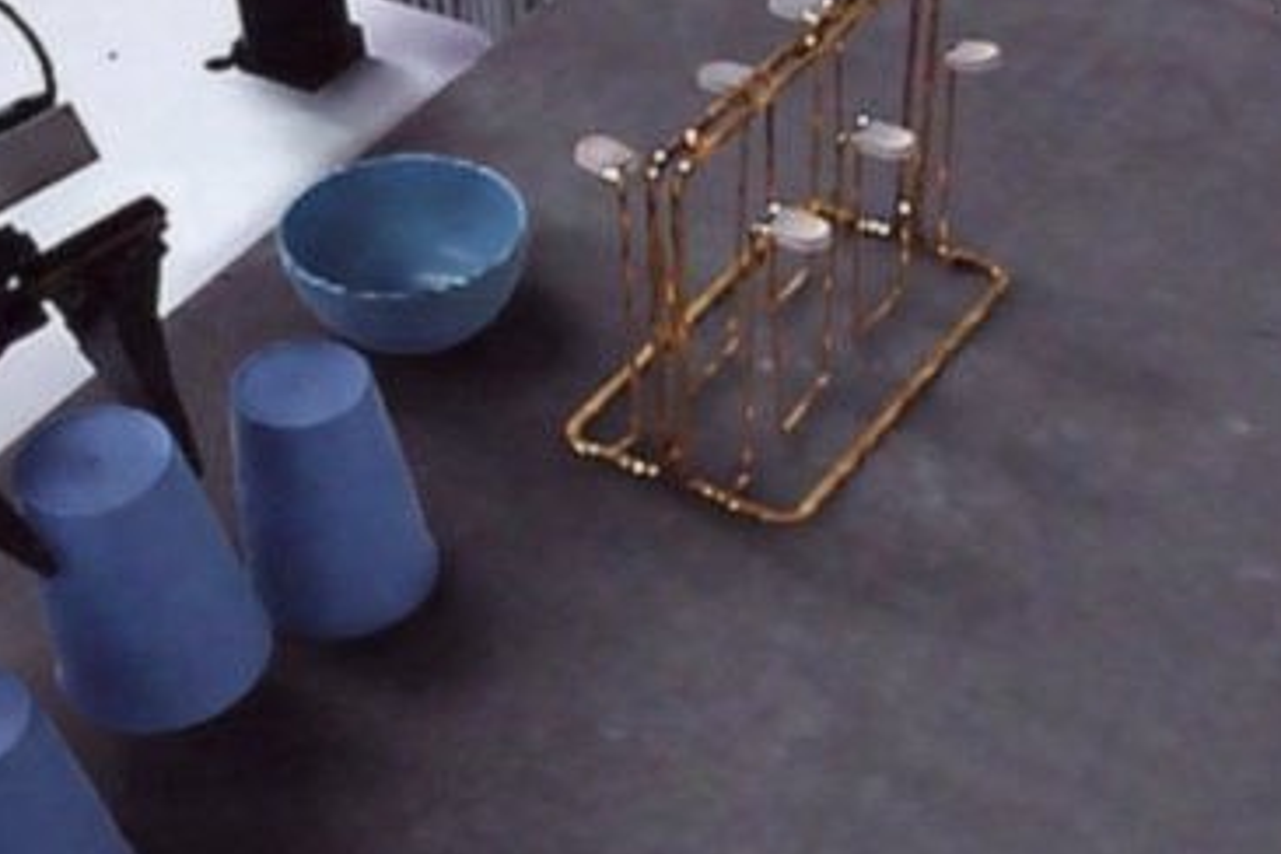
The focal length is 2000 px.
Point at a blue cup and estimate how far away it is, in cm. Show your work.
Location: (117, 540)
Edges: (107, 406), (181, 727)
Size in pixels = √((181 − 107)² + (727 − 406)²) = 329 px
Actual size ≈ 12.7 cm
Depth = focal length × actual size / size in pixels = 2000 × 12.7 / 329 = 77.2 cm
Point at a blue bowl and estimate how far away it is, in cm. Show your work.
Location: (439, 253)
Edges: (280, 253), (525, 253)
Size in pixels = 525 − 280 = 245 px
Actual size ≈ 11.9 cm
Depth = focal length × actual size / size in pixels = 2000 × 11.9 / 245 = 97.1 cm
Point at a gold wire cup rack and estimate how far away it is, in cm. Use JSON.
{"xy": [621, 159], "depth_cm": 86.8}
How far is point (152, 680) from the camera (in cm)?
76.2
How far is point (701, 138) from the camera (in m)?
0.82
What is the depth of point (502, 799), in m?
0.81
